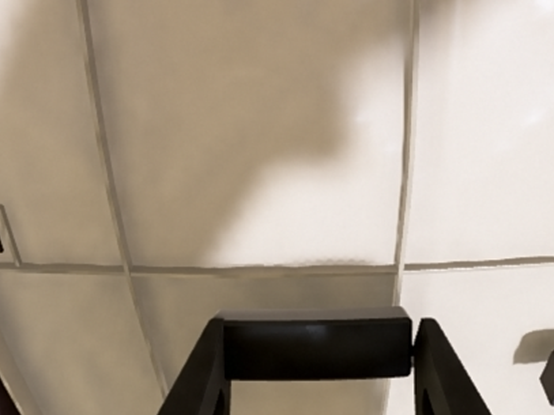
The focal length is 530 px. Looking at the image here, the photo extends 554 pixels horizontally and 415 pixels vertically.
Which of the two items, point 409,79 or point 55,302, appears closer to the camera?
point 409,79

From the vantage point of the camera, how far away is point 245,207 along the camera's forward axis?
0.125m

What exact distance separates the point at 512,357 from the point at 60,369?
142 mm

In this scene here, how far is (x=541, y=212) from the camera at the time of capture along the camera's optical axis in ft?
0.400

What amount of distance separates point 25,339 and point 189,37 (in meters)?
0.110

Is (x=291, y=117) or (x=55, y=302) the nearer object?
(x=291, y=117)

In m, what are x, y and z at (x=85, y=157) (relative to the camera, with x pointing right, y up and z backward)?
(-0.045, 0.011, -0.119)

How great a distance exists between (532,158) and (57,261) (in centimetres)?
12.4

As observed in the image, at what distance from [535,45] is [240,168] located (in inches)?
2.78

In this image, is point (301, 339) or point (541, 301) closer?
point (301, 339)

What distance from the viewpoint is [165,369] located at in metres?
0.155

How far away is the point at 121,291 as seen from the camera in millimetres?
140

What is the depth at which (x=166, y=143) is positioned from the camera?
0.117 meters

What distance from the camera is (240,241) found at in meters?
0.130

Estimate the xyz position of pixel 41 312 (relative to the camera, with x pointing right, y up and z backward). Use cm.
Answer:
(-7.0, -3.1, -14.6)

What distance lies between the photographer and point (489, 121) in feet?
0.363

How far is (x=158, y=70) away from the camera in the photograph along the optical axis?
0.109 m

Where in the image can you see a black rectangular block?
(342, 344)
